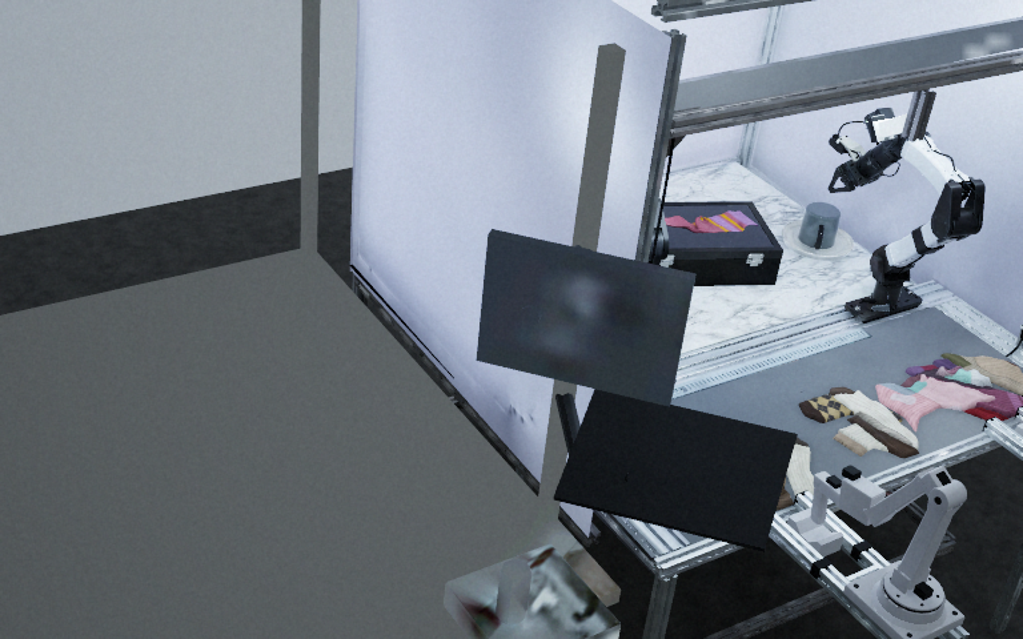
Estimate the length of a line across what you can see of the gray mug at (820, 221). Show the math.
Physical size ≈ 12.6 cm
Edge pixels: (814, 248), (825, 202)
Apparent size = √((825 - 814)² + (248 - 202)²) = 47 px
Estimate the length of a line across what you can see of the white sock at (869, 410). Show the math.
Physical size ≈ 21.5 cm
Edge pixels: (831, 388), (916, 438)
Apparent size = √((916 - 831)² + (438 - 388)²) = 99 px
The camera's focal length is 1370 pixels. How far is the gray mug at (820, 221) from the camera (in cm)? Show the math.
Distance from the camera = focal length · physical size / apparent size = 1370 · 12.6 / 47 = 367.3 cm
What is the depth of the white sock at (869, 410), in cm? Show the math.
Distance from the camera = focal length · physical size / apparent size = 1370 · 21.5 / 99 = 297.5 cm
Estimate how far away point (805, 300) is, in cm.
330.0
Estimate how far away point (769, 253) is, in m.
3.289
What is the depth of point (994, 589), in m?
3.628
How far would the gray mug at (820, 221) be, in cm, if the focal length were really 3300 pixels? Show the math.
Distance from the camera = focal length · physical size / apparent size = 3300 · 12.6 / 47 = 884.7 cm
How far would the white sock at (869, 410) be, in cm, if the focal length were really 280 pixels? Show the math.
Distance from the camera = focal length · physical size / apparent size = 280 · 21.5 / 99 = 60.8 cm
